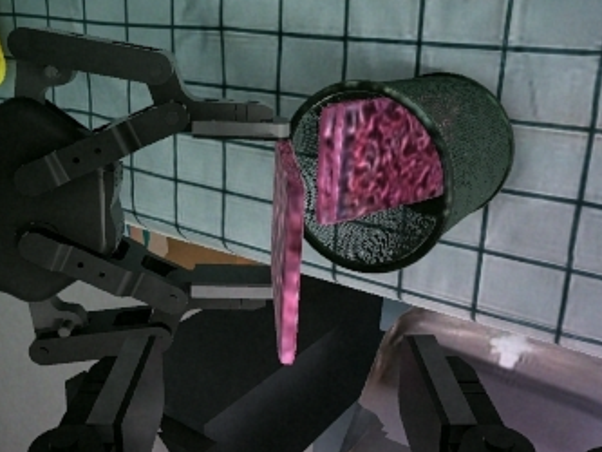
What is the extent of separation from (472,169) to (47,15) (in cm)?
40.2

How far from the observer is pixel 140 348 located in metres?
0.144

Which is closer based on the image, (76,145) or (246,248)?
(76,145)

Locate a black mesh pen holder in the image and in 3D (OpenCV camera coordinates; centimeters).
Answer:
(467, 194), at (7.6, -1.5, 30.3)

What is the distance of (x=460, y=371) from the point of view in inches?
5.71

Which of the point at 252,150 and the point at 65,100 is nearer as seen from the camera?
the point at 252,150

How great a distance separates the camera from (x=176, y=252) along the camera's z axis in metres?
1.366

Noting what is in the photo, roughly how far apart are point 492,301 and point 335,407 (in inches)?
17.89

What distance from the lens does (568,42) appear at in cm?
33.0

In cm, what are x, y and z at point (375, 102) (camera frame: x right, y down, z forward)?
(3.6, -6.0, 31.7)

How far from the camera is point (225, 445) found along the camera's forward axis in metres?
0.603

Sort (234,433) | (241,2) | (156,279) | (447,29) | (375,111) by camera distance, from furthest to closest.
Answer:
(234,433) > (241,2) > (447,29) > (375,111) > (156,279)

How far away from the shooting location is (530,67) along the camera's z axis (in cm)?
34.3

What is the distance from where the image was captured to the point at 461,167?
291mm

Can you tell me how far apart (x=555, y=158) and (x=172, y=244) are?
1.098 m

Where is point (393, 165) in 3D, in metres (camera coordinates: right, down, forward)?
(0.047, -0.031, 0.340)

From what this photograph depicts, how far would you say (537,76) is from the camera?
0.342m

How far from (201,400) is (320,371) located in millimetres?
182
